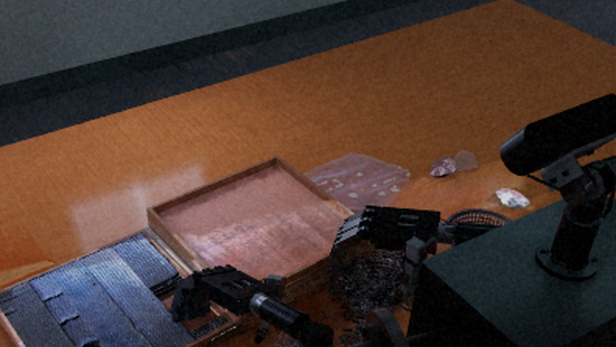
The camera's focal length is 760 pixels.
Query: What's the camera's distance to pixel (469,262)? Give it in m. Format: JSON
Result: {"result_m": 0.88}
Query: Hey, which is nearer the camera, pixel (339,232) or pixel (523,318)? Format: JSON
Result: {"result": "pixel (523,318)"}
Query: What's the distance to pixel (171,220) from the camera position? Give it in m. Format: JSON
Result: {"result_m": 1.82}
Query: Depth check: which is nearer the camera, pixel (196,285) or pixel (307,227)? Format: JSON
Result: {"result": "pixel (196,285)"}
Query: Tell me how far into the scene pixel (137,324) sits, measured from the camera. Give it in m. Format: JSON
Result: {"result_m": 1.59}
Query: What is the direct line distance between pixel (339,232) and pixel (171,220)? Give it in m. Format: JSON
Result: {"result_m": 0.46}
